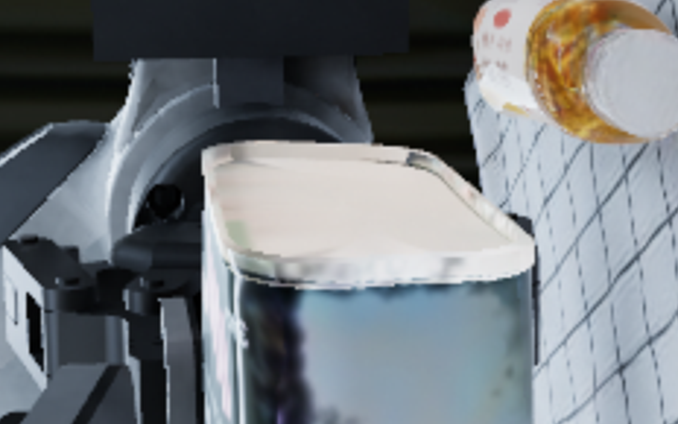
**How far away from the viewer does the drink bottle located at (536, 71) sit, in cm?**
Depth: 51.4 cm.

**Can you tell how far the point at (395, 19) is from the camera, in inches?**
Approximately 15.8 in.

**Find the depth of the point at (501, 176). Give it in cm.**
Estimated at 87.4 cm.

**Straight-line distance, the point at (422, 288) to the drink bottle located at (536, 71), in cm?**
About 32.8 cm.

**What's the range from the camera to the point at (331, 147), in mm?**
The point at (331, 147) sits about 284 mm away.

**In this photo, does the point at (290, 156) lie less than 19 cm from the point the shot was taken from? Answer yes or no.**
no

